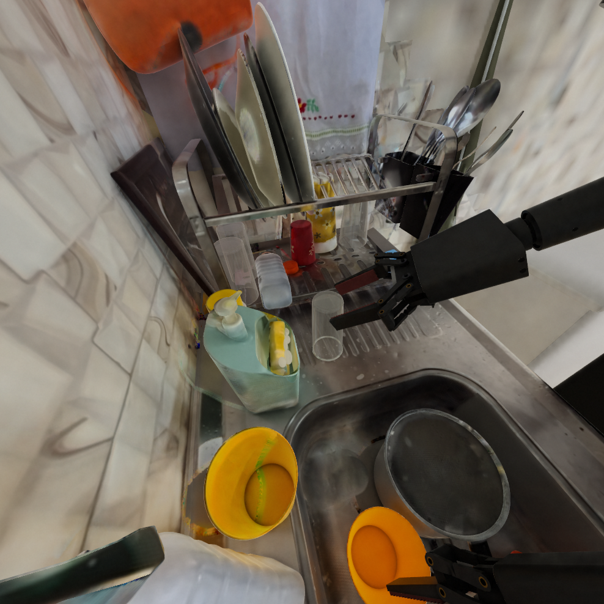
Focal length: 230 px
Which is closer: the spot at pixel (x=49, y=594), the spot at pixel (x=315, y=181)?
The spot at pixel (x=49, y=594)
What depth would a depth sensor at the camera report for the glass @ (x=358, y=220)?
24.2 in
distance camera the rack @ (x=425, y=190)
16.3 in
If I drew a straight line from the glass @ (x=358, y=220) to the rack @ (x=425, y=190), how long would it be?
8.4 in
Let me know the depth of the mint green soap dispenser @ (x=239, y=353).
10.9 in
Depth check: which is nearer the camera, the yellow cup @ (x=266, y=460) or the spot at pixel (x=85, y=567)?
The spot at pixel (x=85, y=567)
I'd like the distance from the camera to the spot at pixel (x=220, y=123).
13.4 in
What is the distance between the mint green soap dispenser @ (x=239, y=353) and the yellow cup @ (x=266, y=460), measured point to point?
6.3 in
